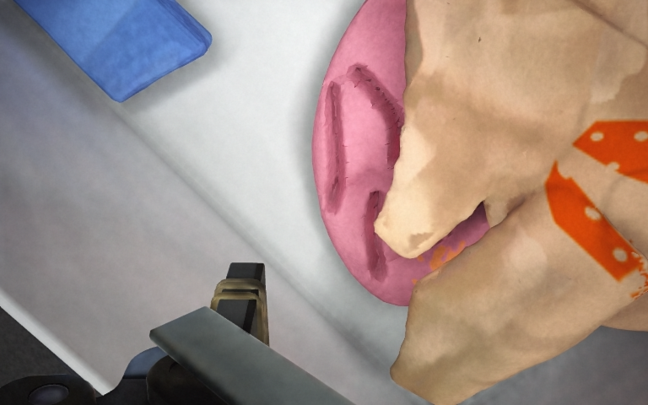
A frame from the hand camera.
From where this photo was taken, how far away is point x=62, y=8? About 34.7cm.
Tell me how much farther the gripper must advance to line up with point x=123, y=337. Around 9.4cm to go.
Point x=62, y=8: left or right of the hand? For point x=62, y=8, it's left.
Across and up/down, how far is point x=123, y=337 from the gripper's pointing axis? The gripper should go 10.5cm to the left and 6.7cm down.
